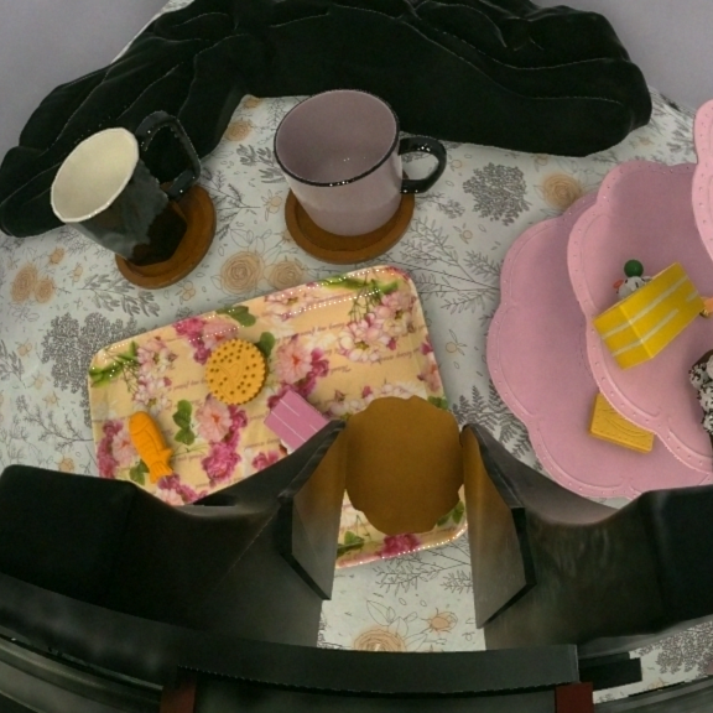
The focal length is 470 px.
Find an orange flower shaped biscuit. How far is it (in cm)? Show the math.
Location: (380, 483)
Endpoints: (404, 398), (404, 533)
Apparent span = 533 − 398 = 135 px
Real span ≈ 4.3 cm
Depth = focal length × real span ÷ apparent span = 470 × 4.3 ÷ 135 = 15.0 cm
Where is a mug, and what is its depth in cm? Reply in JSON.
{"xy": [105, 190], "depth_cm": 32.9}
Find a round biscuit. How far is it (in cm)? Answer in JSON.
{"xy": [244, 365], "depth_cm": 34.5}
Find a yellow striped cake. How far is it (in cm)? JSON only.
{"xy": [661, 305], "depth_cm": 21.3}
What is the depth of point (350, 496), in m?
0.141
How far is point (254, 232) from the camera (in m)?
0.382
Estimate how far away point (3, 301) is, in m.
0.384
